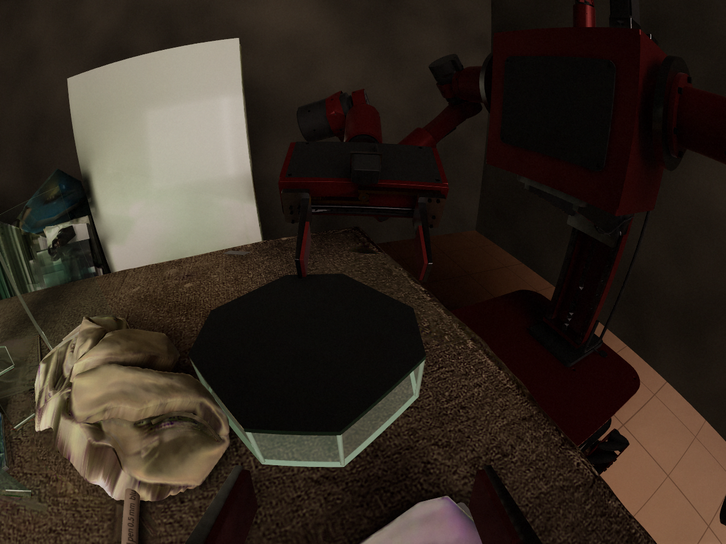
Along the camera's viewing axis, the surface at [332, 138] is 1711 mm out.
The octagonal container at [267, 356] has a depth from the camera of 184 mm.
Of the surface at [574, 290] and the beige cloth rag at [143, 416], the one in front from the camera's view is the beige cloth rag at [143, 416].
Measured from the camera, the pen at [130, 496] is 117 mm away.
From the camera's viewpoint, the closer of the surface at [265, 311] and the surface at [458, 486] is the surface at [458, 486].
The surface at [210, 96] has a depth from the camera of 913 mm.
